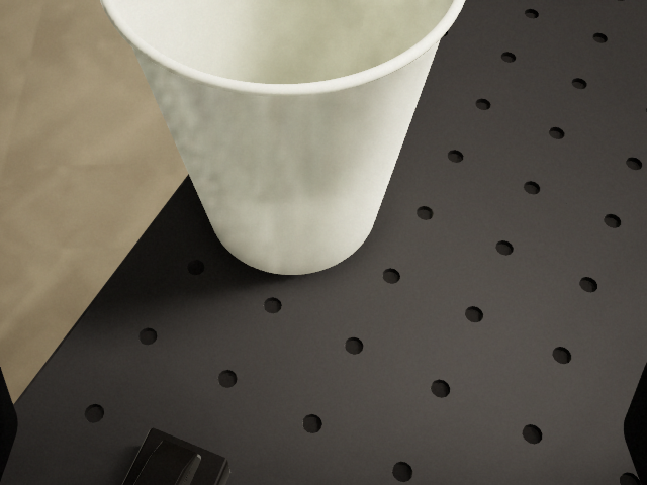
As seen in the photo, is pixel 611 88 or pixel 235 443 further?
pixel 611 88

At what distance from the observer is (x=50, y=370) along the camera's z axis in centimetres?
23.6

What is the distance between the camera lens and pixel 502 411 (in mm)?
231

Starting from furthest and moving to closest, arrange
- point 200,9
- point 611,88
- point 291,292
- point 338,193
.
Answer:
point 611,88 → point 291,292 → point 200,9 → point 338,193

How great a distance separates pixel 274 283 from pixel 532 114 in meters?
0.12

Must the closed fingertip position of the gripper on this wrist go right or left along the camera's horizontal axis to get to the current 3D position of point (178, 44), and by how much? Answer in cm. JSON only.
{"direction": "left", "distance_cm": 4.3}

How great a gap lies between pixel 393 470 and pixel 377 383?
0.03 m

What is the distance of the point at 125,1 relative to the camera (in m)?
0.19

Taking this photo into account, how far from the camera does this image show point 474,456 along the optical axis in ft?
0.73

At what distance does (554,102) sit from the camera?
296mm

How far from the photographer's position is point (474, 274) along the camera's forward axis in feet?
0.84

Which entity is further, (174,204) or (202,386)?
(174,204)

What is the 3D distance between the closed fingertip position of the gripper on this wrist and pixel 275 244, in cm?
12.4

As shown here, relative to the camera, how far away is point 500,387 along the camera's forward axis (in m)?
0.23

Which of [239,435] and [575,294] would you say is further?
[575,294]

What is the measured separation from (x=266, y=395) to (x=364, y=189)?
0.07m

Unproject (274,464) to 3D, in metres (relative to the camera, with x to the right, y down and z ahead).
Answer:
(-0.015, 0.066, 0.222)

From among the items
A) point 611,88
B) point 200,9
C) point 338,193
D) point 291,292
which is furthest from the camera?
point 611,88

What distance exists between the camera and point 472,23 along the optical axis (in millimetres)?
318

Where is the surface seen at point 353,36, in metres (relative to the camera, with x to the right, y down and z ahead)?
(0.010, -0.067, 0.244)

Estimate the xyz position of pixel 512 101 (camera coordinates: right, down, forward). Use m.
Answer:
(0.075, -0.056, 0.296)

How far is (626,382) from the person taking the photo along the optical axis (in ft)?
0.77

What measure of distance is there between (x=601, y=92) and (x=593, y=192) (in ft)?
0.16

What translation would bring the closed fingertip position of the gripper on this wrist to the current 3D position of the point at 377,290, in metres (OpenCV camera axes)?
(0.019, 0.007, 0.142)

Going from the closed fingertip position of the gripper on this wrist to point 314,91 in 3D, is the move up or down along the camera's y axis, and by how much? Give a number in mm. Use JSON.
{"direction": "up", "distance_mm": 41}

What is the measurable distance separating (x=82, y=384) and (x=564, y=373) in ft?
0.50

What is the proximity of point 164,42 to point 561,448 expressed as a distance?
0.17 m
